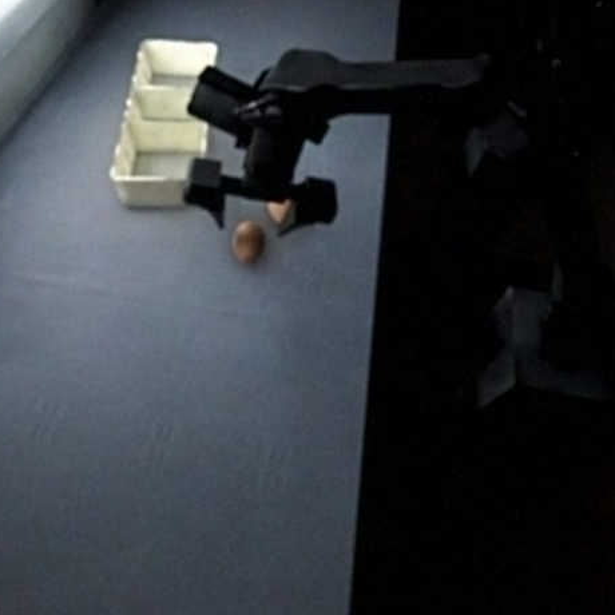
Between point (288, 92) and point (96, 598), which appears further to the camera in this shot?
point (96, 598)

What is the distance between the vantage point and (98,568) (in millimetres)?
594

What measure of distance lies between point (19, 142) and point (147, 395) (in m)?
0.447

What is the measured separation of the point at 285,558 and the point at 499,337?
397 millimetres

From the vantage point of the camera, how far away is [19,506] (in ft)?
2.000

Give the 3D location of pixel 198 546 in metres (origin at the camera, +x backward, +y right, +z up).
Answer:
(-0.605, -0.103, -0.219)

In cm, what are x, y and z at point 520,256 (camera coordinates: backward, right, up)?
(-163.0, 70.2, 19.7)

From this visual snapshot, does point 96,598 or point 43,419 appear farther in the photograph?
point 43,419

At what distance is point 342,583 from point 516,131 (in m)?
0.475

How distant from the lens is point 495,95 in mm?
375

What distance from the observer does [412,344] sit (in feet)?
4.125

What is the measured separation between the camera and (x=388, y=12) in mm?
962

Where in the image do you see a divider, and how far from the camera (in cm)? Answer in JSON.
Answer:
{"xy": [146, 131], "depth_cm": 74.3}

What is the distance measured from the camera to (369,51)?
911mm

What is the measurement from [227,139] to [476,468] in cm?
103.6

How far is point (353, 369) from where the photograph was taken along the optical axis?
67.9 cm

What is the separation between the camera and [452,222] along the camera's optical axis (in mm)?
1222
